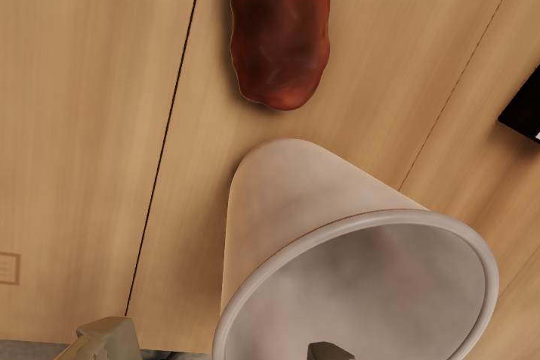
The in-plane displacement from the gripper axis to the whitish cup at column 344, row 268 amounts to 5.6 cm to the right and 3.0 cm down.
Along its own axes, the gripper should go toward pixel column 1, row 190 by 12.7 cm to the left and 1.0 cm up.
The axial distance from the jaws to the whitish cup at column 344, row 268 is 8.1 cm.
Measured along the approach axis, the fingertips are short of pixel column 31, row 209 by 9.9 cm.
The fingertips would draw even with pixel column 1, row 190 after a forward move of 9.6 cm.
